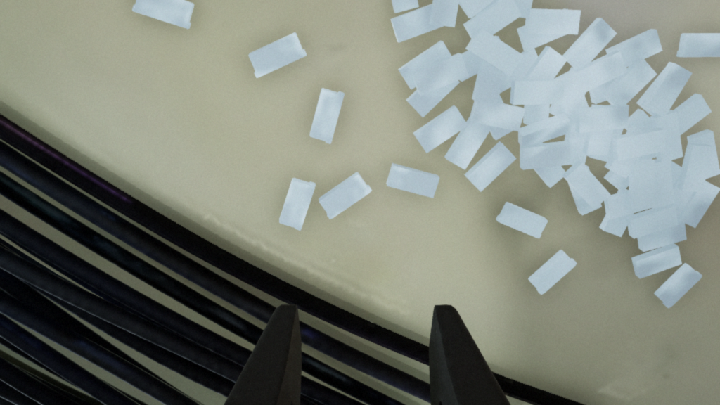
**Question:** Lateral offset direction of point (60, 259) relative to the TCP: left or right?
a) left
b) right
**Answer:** a

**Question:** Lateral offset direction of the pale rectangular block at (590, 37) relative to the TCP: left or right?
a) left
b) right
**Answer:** b

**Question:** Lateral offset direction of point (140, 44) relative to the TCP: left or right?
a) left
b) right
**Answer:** a

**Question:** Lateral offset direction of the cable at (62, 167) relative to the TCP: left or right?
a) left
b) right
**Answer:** a

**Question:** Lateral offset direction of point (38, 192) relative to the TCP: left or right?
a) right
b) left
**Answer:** b

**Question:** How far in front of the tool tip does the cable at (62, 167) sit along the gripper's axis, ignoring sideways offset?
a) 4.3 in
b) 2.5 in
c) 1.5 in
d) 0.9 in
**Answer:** b

